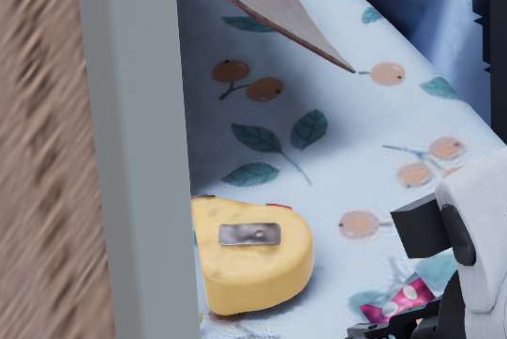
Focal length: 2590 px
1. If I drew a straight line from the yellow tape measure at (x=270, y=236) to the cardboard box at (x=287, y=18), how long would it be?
0.14 metres.
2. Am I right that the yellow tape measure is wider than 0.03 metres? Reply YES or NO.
YES.
